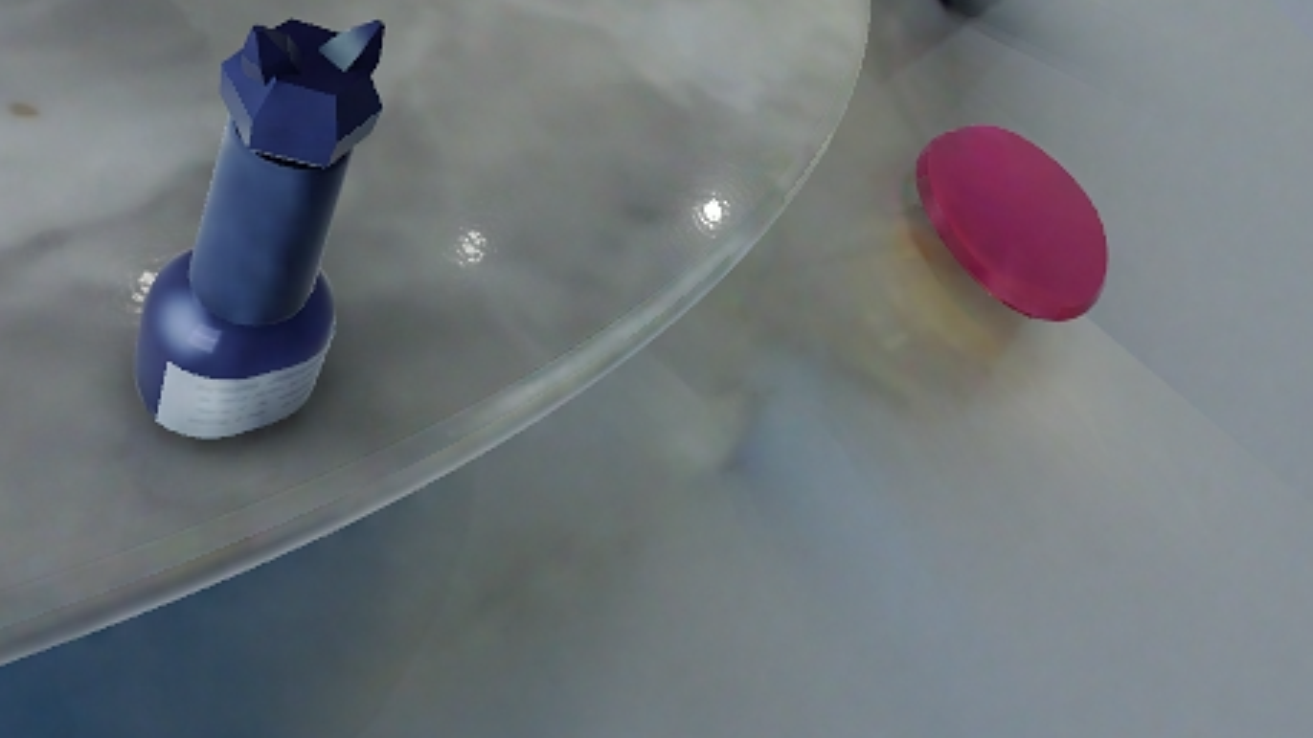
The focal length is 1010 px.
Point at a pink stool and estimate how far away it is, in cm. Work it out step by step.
Pixel: (1007, 245)
Endpoints: (933, 139), (1097, 302)
Apparent span = √((1097 - 933)² + (302 - 139)²) = 231 px
Physical span ≈ 19.3 cm
Distance = focal length · physical span / apparent span = 1010 · 19.3 / 231 = 84.4 cm
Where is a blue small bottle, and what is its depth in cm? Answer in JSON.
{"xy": [274, 371], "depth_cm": 18.5}
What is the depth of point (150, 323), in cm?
17.8
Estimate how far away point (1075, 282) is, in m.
0.844
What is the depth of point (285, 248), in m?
0.164
